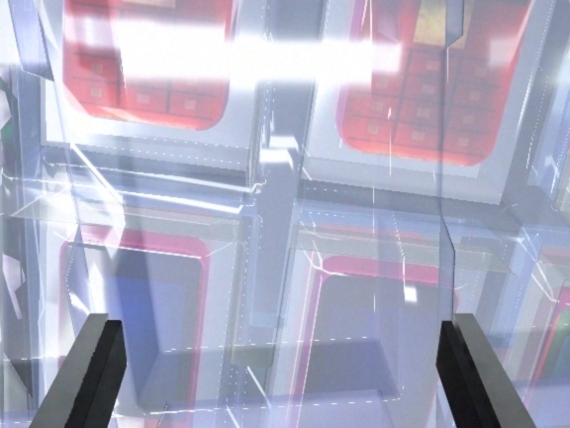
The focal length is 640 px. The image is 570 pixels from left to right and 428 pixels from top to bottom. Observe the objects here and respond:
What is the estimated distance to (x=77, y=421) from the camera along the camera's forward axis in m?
0.11

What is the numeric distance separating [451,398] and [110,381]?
2.68 inches

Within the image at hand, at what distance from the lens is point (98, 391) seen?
0.388 ft

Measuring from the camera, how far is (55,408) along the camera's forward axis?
0.367 ft

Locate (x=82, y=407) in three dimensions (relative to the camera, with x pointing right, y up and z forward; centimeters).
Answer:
(-3.6, -3.4, 11.3)

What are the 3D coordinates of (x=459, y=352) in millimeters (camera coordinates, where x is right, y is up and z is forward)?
(34, -27, 128)

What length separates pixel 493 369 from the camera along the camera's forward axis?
12.2cm

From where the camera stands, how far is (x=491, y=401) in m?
0.12

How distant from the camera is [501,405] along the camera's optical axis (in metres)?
0.11

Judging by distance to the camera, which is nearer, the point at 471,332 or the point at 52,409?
the point at 52,409

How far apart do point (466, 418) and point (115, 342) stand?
0.07 metres

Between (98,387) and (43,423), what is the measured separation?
0.01 m

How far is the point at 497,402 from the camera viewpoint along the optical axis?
11.4 centimetres

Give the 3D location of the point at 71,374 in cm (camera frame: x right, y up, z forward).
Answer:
(-4.0, -3.0, 12.0)

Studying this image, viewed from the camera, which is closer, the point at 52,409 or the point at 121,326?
the point at 52,409

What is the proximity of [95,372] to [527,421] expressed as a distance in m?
0.08

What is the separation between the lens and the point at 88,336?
5.12 inches

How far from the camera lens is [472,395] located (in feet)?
0.38

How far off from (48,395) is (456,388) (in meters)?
0.08
